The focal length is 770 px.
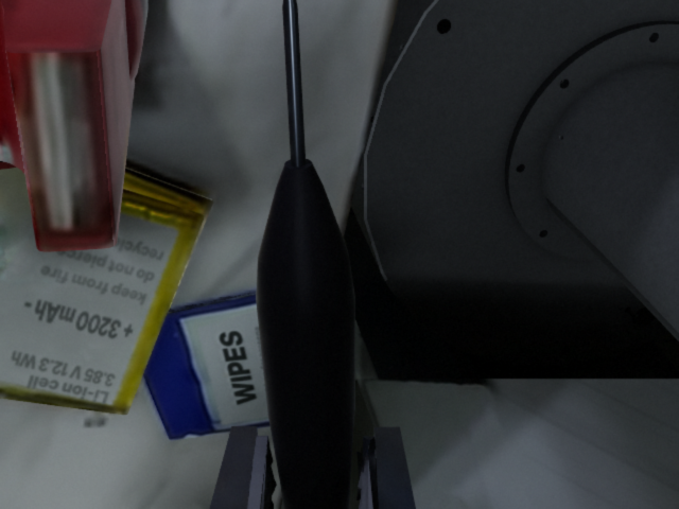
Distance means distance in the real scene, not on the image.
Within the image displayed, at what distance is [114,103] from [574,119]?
61.6 centimetres

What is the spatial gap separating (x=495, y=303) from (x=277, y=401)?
0.738m

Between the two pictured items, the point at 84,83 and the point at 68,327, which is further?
the point at 68,327

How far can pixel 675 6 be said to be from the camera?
67.6 cm

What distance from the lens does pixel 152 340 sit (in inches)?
9.40

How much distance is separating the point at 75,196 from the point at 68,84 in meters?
0.019

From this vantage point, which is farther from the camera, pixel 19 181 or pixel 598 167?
pixel 598 167

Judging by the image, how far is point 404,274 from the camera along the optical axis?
30.69 inches

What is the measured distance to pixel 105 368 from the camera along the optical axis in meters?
0.241

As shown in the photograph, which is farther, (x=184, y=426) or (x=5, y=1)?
(x=184, y=426)

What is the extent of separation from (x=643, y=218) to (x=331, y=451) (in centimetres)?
53.2

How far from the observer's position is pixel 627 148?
62.6cm

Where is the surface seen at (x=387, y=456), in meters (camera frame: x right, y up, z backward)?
(0.008, -0.033, -0.126)

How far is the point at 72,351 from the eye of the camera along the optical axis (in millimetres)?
235

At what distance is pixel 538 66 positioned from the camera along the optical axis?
0.680 metres

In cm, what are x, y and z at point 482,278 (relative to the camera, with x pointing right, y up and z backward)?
(15.0, -2.5, -80.5)

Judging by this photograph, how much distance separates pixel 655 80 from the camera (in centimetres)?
66.2
